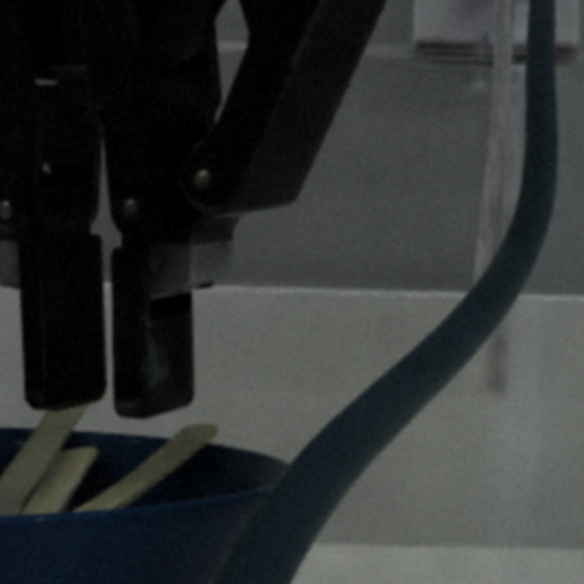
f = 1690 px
<question>Which would the camera see as farther away: the beige cutlery at (164, 462) or the point at (440, 363)? Answer in a sentence.</question>
<answer>The beige cutlery at (164, 462) is the farther one.</answer>
<question>I'm trying to tell which is farther from the camera, the point at (280, 258) or the point at (175, 451). Answer in a sentence.</question>
<answer>The point at (280, 258) sits farther back.</answer>
<question>What's the camera's distance to the point at (49, 222)? Answer in a sentence.</question>
<answer>That's 0.373 meters.</answer>
<question>Work out how far the point at (49, 222) is from the point at (179, 30). Tell me briefly.</question>
<answer>roughly 0.054 meters</answer>
<question>The point at (280, 258) and the beige cutlery at (164, 462): distance? Answer in a sentence.</question>
<answer>I get 0.315 meters.</answer>
